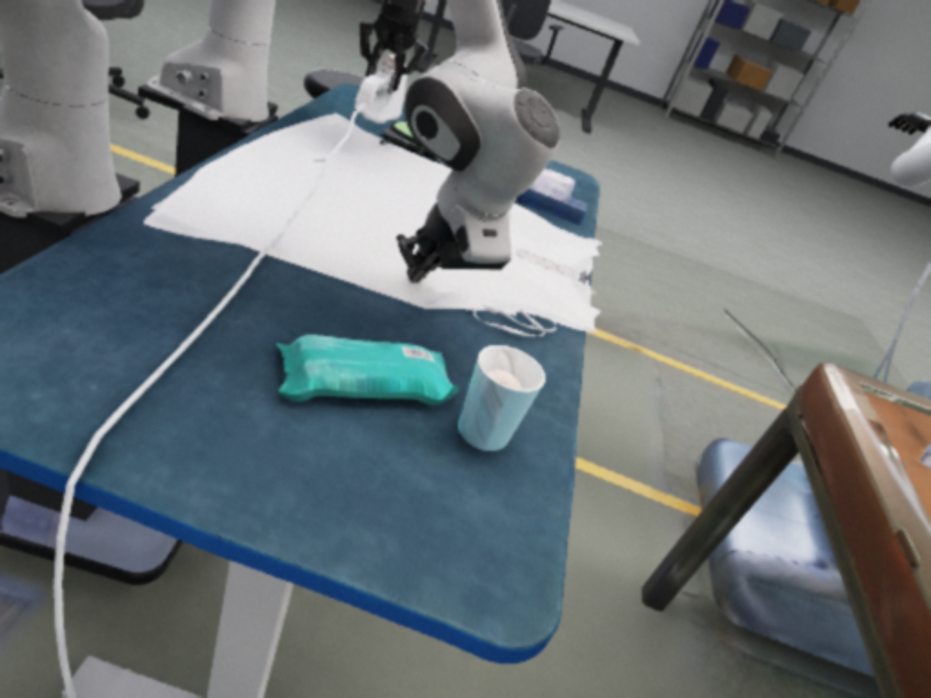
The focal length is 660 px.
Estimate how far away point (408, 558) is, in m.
0.611
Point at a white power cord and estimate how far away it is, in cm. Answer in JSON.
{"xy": [71, 695], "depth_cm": 63.4}
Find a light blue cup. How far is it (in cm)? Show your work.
Location: (479, 420)
Endpoints: (472, 445), (520, 351)
Span in pixels = sqrt((520 - 472)^2 + (445 - 351)^2) = 106 px
Real span ≈ 12.0 cm
Distance from the camera = focal length * real span / span in pixels = 660 * 12.0 / 106 = 74.7 cm
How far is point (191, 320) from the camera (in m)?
0.782
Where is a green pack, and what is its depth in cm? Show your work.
Location: (317, 375)
Endpoints: (285, 367), (445, 371)
Span in pixels = sqrt((445 - 285)^2 + (371 - 367)^2) = 160 px
Real span ≈ 18.7 cm
Distance from the camera = focal length * real span / span in pixels = 660 * 18.7 / 160 = 77.1 cm
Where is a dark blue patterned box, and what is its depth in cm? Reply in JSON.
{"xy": [548, 204], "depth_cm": 139.2}
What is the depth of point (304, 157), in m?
1.246
